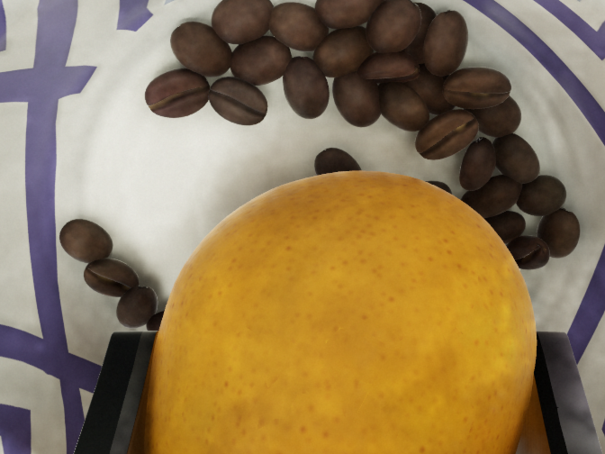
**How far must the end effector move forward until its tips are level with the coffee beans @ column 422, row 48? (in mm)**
Estimated 31 millimeters.

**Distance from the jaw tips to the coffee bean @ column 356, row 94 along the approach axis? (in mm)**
Around 29 millimeters forward.

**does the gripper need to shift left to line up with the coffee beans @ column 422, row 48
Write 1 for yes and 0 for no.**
0

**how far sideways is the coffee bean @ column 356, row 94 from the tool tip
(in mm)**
Should be 3 millimeters to the right.

